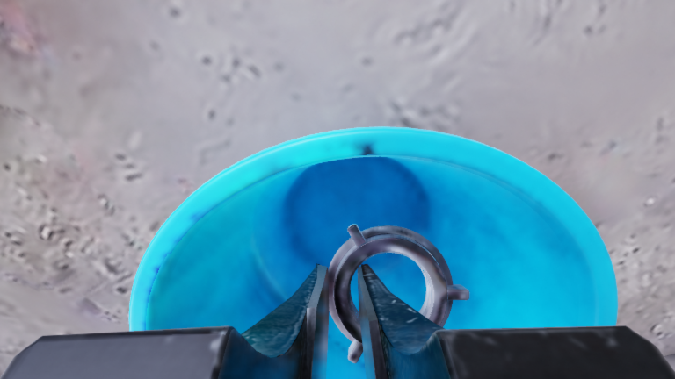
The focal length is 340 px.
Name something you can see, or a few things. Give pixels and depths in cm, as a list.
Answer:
- dark grey ring nut (438, 294): 13.6 cm

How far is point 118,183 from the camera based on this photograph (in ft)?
0.68

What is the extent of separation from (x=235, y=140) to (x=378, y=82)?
8.8 centimetres

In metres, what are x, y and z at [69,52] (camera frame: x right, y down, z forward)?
(-0.141, -0.072, 0.178)

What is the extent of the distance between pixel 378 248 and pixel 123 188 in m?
0.17

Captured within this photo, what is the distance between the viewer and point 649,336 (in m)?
0.26

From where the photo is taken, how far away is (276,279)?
0.644 feet

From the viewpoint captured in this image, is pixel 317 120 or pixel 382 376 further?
pixel 317 120

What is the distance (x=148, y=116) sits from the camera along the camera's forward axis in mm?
191

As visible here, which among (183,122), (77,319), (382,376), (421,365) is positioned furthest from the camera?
(77,319)

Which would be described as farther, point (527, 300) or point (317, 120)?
point (317, 120)

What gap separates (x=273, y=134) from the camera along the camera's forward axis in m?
0.20

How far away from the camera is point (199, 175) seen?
0.676 ft

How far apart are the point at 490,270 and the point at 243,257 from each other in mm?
120

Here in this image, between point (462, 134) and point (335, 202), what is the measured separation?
3.36 inches

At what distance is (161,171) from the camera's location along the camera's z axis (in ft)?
0.67

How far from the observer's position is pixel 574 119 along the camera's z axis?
193mm

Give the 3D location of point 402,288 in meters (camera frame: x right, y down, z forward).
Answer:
(0.041, 0.062, 0.212)
